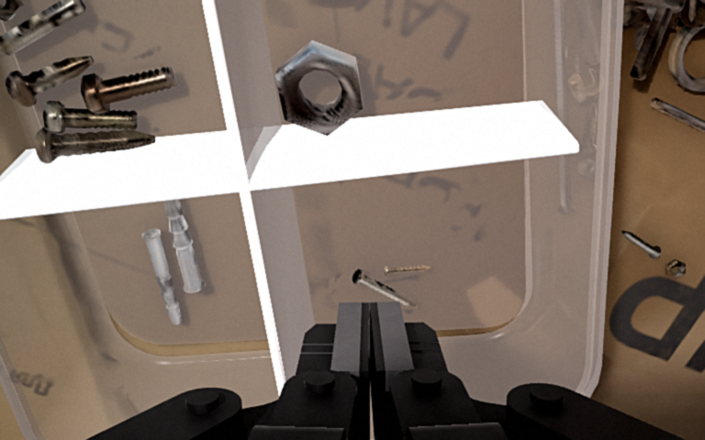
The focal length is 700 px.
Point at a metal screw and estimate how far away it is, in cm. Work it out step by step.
Pixel: (48, 141)
Opposite edges: (34, 145), (134, 147)
Apparent span = √((134 - 34)² + (147 - 145)²) = 100 px
Physical span ≈ 3.1 cm
Distance from the camera = focal length × physical span / apparent span = 700 × 3.1 / 100 = 21.7 cm
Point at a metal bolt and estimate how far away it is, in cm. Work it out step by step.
Pixel: (55, 115)
Opposite edges: (43, 117), (138, 117)
Apparent span = 138 - 43 = 95 px
Physical span ≈ 3.0 cm
Distance from the camera = focal length × physical span / apparent span = 700 × 3.0 / 95 = 22.1 cm
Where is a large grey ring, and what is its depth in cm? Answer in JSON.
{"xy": [677, 62], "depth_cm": 23.0}
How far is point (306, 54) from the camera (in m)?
0.215
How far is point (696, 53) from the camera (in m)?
0.234
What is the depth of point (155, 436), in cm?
10.0
